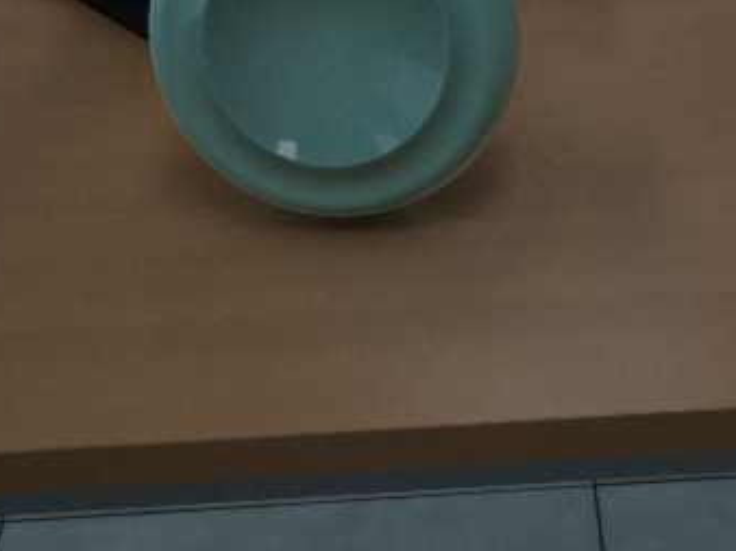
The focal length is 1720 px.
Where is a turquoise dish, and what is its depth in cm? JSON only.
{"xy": [279, 75], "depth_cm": 82.1}
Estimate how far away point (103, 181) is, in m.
0.90
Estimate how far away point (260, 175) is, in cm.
83.8
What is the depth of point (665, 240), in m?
0.83
